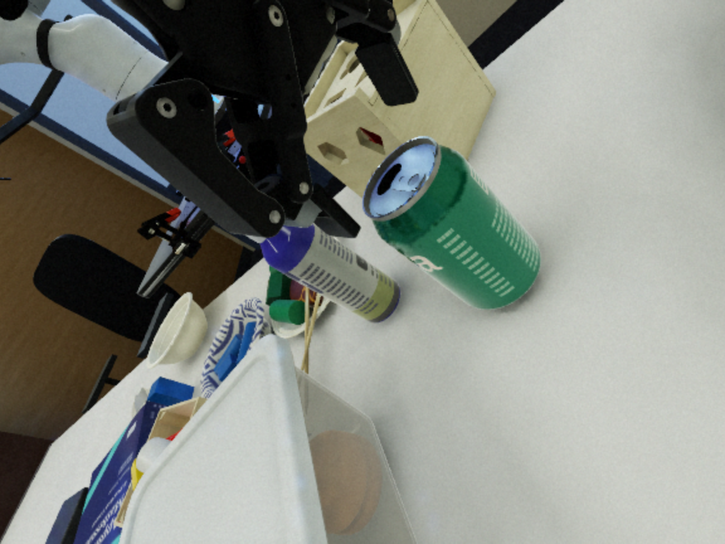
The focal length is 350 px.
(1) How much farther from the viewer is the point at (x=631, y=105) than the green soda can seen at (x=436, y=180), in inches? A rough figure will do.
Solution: 3 inches
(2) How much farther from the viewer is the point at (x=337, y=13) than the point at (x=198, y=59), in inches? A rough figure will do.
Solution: 2 inches
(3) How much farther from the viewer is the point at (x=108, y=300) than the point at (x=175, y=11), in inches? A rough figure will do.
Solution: 58 inches
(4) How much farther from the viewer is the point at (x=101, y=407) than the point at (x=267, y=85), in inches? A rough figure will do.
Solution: 38 inches
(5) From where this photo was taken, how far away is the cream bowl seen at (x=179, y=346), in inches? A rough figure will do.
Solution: 25 inches
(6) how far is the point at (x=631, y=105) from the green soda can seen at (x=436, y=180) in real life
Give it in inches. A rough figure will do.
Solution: 7 inches
